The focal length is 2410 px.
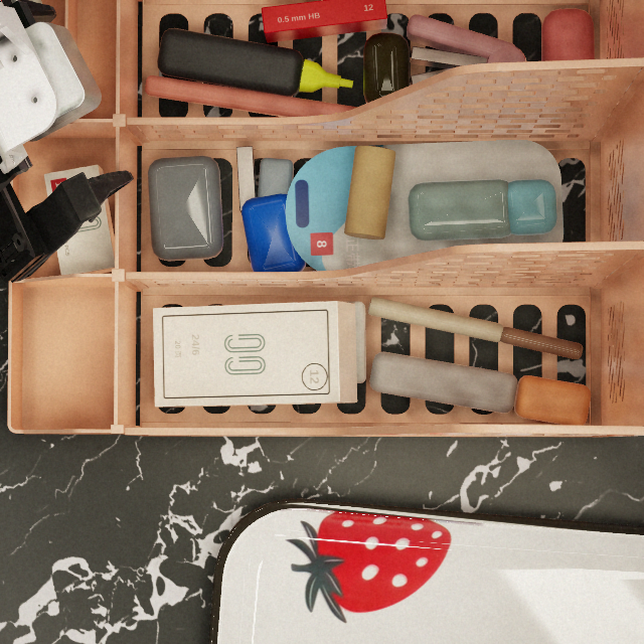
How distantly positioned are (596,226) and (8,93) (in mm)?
393

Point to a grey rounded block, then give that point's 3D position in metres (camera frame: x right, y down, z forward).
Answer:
(174, 205), at (-0.079, -0.063, 1.300)

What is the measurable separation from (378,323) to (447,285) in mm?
47

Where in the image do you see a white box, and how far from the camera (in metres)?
(261, 354), 1.271 metres

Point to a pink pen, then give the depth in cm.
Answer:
(161, 85), 131.4 cm

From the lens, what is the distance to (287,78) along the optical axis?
1309mm

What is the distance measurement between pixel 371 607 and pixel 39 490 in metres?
0.193

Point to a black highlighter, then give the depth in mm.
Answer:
(261,63), 1310 mm

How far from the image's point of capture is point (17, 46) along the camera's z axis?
1.039 m

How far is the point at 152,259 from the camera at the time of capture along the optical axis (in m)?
1.323

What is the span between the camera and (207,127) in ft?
4.137

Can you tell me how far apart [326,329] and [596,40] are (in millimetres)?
224

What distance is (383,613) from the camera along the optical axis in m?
1.311

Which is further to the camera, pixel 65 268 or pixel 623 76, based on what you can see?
pixel 65 268

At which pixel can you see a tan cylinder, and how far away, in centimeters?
(367, 202), 127.5 centimeters

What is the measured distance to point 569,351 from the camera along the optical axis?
1306 millimetres

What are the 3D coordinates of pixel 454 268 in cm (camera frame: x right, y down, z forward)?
(6.4, -2.6, 116.2)

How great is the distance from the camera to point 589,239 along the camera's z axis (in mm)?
1318

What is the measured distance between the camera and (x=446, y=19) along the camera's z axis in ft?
4.367

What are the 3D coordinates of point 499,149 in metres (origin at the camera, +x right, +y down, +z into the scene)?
(0.096, -0.093, 1.299)

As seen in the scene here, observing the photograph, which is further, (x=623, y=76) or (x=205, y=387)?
(x=205, y=387)
